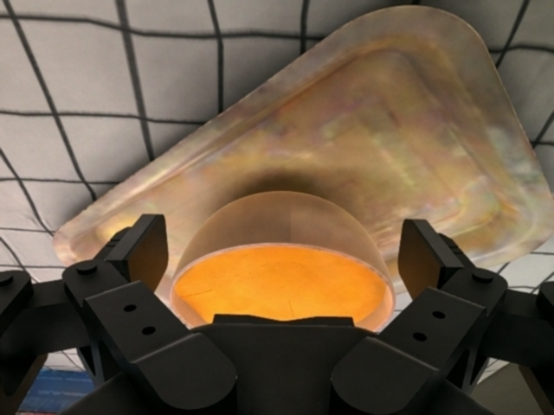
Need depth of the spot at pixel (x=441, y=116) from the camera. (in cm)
Its depth is about 18.7 cm.

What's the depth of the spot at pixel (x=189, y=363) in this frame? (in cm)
Approximately 6.6 cm.

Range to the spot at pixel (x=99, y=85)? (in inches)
7.2 in or so.

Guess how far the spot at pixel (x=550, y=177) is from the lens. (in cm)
About 21.9 cm from the camera.

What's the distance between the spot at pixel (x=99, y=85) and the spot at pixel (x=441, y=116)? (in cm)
15.3 cm or so.

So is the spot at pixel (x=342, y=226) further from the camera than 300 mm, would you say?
No

